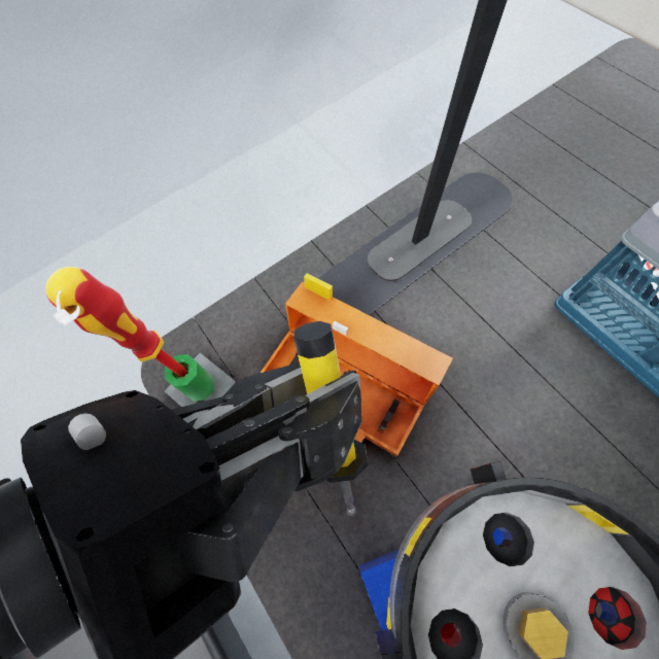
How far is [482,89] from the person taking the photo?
1582mm

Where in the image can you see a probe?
[320, 340]

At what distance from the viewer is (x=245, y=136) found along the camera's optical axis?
1529 millimetres

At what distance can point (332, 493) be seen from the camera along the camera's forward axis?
37.0 cm

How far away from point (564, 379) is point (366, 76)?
5.363ft

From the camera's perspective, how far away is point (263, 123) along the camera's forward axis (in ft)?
5.101

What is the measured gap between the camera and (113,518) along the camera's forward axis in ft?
0.326

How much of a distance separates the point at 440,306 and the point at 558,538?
253mm

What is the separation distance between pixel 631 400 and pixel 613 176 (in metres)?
0.283

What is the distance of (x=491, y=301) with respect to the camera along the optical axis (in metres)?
0.447

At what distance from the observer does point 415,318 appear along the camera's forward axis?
441 millimetres

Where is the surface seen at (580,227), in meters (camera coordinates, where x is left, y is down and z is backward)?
(-0.288, -0.118, -0.483)

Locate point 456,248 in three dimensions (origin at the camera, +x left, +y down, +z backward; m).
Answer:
(-0.145, -0.093, -0.472)

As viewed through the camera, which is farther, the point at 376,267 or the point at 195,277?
the point at 195,277

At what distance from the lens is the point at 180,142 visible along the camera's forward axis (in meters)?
1.529

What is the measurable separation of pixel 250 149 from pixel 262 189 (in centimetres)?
20.7

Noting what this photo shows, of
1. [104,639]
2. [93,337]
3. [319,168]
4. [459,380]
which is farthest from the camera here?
[319,168]

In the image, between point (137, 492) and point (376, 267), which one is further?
point (376, 267)
